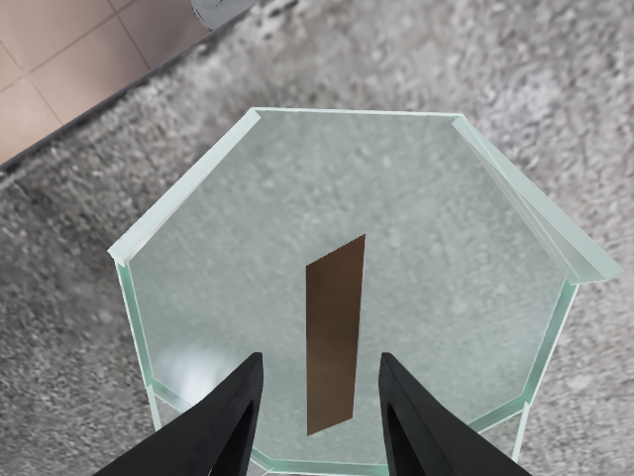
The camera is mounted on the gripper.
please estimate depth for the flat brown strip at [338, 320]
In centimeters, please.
9.8 cm
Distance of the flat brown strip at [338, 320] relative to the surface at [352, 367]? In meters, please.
0.020 m
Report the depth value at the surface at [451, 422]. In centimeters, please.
6.3 cm
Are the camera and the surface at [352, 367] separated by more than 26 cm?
no
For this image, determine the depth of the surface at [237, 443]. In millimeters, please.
88 mm
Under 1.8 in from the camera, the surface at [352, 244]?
no
